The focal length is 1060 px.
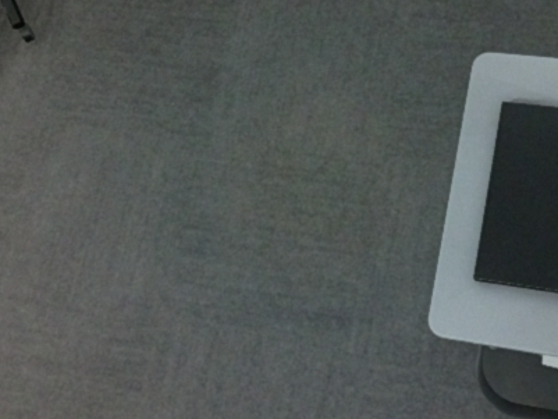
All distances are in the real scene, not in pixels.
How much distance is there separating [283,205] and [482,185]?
1023mm

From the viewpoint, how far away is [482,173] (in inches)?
71.29

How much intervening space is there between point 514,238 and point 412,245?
2.978ft

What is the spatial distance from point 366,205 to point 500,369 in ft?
1.95

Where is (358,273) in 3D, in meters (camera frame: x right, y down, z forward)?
(0.199, 0.160, 2.662)

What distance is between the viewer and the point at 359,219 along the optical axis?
106.48 inches

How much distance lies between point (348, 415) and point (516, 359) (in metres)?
0.46

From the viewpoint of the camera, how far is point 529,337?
1.71 m

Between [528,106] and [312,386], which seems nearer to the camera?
[528,106]

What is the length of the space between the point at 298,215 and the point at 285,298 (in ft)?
0.73

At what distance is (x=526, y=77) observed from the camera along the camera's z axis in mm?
1842

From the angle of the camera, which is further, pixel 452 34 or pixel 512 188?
pixel 452 34

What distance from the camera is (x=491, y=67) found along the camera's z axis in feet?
6.12

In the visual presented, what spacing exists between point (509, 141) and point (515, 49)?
39.86 inches

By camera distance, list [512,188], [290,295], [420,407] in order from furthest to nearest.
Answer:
[290,295], [420,407], [512,188]

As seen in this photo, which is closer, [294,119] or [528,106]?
[528,106]

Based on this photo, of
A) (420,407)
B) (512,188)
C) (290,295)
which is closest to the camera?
(512,188)

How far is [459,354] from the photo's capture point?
253.7 cm

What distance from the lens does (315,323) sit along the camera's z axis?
2.65m

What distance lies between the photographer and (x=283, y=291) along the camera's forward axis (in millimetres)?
2699

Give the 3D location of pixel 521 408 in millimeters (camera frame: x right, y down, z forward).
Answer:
(525, 431, 2298)

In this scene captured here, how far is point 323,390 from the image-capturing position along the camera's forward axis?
2596 millimetres

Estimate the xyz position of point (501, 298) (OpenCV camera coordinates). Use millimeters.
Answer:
(366, 146, 1738)
